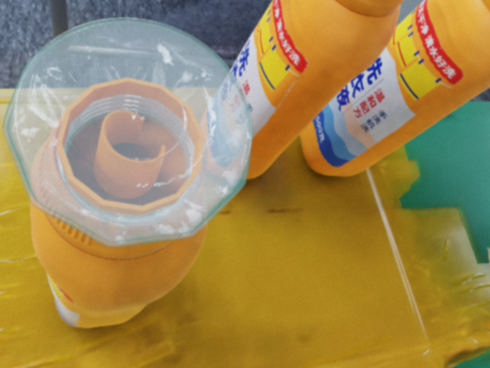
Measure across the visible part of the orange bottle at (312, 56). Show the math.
Real size: about 7.6 cm
Edge pixels: (261, 18), (348, 83)
Size in the image = sqrt((348 - 261)^2 + (83 - 18)^2) = 109 px
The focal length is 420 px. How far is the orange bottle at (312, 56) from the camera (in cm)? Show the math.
Depth = focal length * real size / size in the image = 420 * 7.6 / 109 = 29.3 cm
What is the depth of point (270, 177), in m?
0.452
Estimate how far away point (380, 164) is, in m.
0.509
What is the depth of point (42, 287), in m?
0.347
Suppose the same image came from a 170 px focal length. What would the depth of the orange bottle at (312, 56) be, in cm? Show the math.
Depth = focal length * real size / size in the image = 170 * 7.6 / 109 = 11.9 cm
